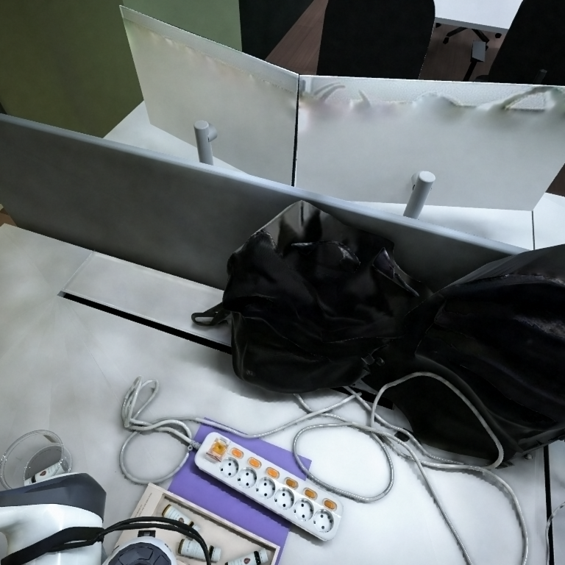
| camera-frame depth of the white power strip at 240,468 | 0.81 m |
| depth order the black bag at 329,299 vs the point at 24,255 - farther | The point at 24,255 |
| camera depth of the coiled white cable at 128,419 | 0.83 m |
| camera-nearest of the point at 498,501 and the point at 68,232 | The point at 498,501 |
